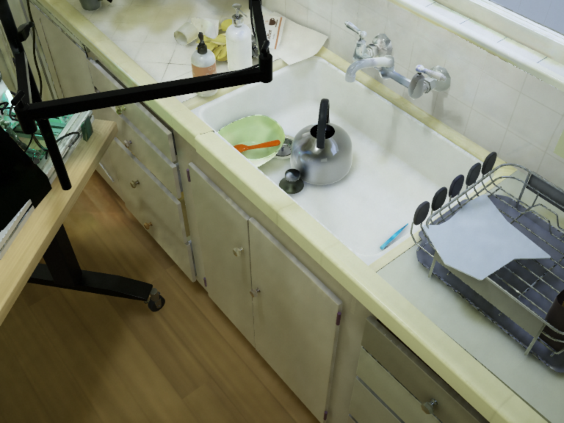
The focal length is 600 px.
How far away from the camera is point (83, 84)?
2.192m

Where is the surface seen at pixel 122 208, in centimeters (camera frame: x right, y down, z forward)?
(-71.1, -1.1, 265.2)

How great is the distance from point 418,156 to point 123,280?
3.840 ft

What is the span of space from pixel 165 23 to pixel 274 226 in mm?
892

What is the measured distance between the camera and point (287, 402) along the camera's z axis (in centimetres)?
204.0

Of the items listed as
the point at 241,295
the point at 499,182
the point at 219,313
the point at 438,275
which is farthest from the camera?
the point at 219,313

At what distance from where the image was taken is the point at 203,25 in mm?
1890

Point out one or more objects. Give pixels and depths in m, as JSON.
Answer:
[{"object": "grey kettle", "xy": [327, 145], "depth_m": 1.655}, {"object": "pale flat sheet", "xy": [475, 255], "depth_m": 1.157}, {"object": "sink cabinet door", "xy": [289, 320], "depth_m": 1.676}, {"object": "off-white hollow cylinder", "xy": [189, 29], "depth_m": 1.857}, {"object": "dish rack", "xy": [516, 285], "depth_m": 1.250}]

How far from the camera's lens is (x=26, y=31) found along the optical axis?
3.909ft

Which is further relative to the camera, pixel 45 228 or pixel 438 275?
pixel 45 228

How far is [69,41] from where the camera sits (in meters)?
2.081

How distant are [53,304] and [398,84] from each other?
1.539m

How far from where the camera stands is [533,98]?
1.369m

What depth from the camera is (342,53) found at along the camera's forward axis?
6.015 feet

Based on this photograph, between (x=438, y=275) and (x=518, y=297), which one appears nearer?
(x=518, y=297)

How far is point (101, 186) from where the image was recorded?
108.09 inches

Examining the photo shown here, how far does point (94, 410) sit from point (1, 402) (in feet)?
1.058

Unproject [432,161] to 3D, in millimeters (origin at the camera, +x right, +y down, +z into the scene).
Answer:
(422, -141, 1668)
